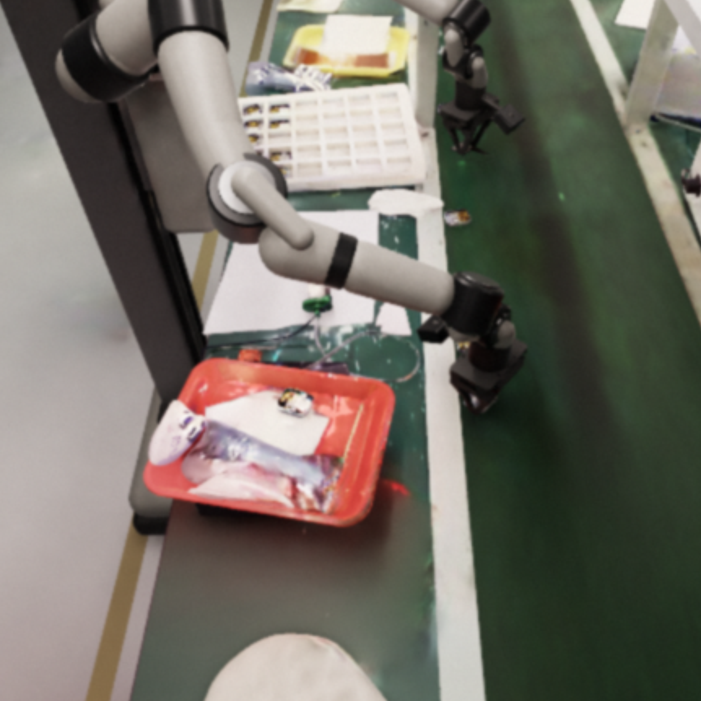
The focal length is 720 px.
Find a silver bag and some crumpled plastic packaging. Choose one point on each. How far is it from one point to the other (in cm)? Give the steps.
Silver bag: pixel (291, 80), depth ≈ 165.7 cm
Crumpled plastic packaging: pixel (215, 456), depth ≈ 91.6 cm
Difference across the image ≈ 75.8 cm
Depth difference = 165.7 - 91.6 = 74.1 cm
Total distance = √(difference across the image² + depth difference²) = √(75.8² + 74.1²) = 106.0 cm
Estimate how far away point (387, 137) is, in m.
1.488
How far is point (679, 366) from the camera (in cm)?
109.9
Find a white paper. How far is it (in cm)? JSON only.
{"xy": [278, 428], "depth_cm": 95.4}
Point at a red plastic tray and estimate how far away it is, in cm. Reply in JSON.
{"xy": [373, 428], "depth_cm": 93.8}
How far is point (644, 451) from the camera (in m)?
1.001
